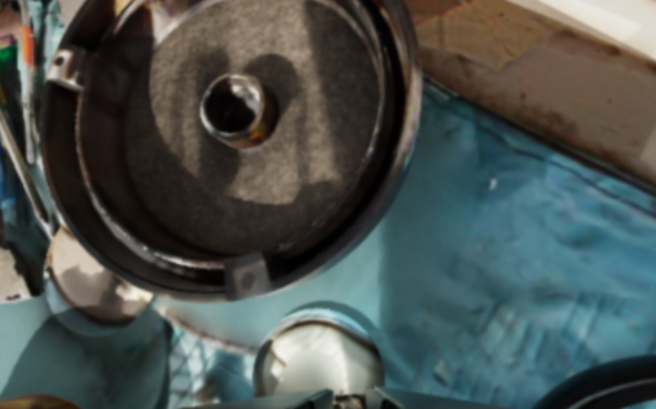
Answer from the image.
Give me the direct distance from the dark round metal housing at pixel (261, 65) to the black ring at pixel (587, 403).
Approx. 21.9cm
Depth to the dark round metal housing at pixel (261, 65), please.
Approx. 24.2cm
I'd like the distance from the camera to the black ring at pixel (587, 403).
Approx. 17.7cm
Need depth of the point at (468, 264) from the camera.
Approx. 21.7cm
The point at (261, 86) is how far from the camera?
Approx. 22.2cm
